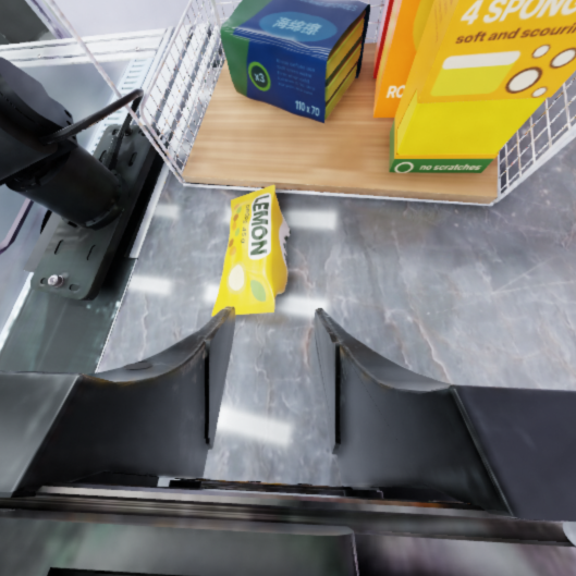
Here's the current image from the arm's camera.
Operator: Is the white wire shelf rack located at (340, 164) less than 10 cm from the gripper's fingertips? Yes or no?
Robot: no
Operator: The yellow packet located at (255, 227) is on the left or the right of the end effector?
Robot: left
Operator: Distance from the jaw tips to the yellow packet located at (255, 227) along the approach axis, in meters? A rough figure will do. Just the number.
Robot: 0.08
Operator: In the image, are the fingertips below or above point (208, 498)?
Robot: above
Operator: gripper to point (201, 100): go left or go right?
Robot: left
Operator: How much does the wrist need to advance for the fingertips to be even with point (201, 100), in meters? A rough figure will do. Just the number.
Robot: 0.29
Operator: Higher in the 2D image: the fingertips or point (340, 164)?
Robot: point (340, 164)
